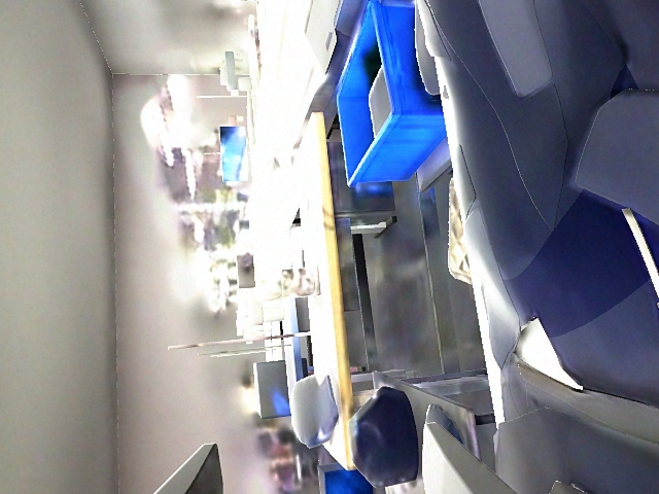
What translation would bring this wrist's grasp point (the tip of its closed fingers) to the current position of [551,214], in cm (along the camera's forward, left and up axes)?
(31.2, -19.5, 7.5)

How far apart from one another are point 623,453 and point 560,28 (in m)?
0.37

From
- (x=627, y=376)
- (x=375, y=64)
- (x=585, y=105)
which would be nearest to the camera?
(x=585, y=105)

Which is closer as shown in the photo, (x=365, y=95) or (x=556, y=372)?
(x=556, y=372)

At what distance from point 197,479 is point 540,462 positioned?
550mm

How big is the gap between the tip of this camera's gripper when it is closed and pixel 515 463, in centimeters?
56.5

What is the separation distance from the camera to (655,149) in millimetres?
332

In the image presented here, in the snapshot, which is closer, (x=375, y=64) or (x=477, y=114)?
(x=477, y=114)

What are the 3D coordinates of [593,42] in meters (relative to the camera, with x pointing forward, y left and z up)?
(0.353, -0.194, 0.150)

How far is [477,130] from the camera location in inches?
19.01

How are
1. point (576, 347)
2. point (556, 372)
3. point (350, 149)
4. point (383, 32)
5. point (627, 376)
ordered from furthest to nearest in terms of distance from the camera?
point (350, 149) → point (383, 32) → point (556, 372) → point (576, 347) → point (627, 376)

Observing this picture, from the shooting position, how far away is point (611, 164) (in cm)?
36.0

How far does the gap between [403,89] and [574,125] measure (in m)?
0.97

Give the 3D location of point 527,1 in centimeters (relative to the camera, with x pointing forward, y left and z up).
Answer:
(39.5, -16.3, 20.2)

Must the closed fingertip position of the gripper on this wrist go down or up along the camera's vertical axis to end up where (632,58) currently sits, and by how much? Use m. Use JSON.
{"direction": "up", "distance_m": 0.177}

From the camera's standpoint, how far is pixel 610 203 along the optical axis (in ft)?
1.23

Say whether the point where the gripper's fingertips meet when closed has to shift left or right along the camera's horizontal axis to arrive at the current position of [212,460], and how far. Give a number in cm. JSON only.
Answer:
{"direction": "left", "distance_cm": 2.2}

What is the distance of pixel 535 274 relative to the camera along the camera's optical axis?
1.514 ft

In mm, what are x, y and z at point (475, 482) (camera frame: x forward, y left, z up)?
(76, -23, -37)

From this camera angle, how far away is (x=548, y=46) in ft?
1.29

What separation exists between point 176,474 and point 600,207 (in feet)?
1.27

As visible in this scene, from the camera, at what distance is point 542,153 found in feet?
1.35

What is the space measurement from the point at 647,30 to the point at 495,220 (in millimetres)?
206

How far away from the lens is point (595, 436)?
467 mm

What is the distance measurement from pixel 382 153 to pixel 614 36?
120.0cm

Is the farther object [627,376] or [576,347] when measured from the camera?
[576,347]

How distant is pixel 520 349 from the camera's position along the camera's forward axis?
60.0cm
